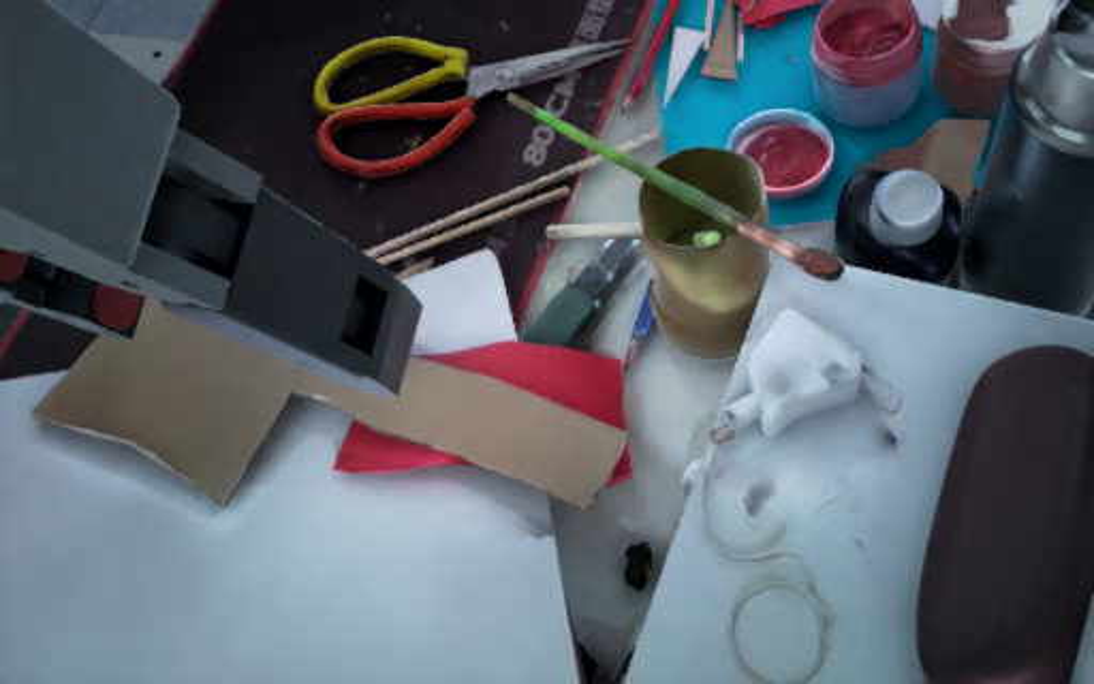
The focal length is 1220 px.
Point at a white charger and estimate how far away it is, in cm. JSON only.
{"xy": [787, 351], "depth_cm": 53.8}
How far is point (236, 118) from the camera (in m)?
0.794
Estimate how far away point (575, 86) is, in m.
0.766
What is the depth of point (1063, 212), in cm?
52.0
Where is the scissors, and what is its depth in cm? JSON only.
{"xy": [520, 75], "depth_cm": 76.8}
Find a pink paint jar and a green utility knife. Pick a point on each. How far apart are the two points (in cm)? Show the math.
Pink paint jar: at (853, 67), depth ≈ 67.4 cm
Green utility knife: at (554, 325), depth ≈ 67.9 cm
Offset in the image plane ≈ 21.8 cm
Depth offset = 67.9 - 67.4 = 0.5 cm
Total distance = √(offset in the image plane² + depth offset²) = √(21.8² + 0.5²) = 21.8 cm
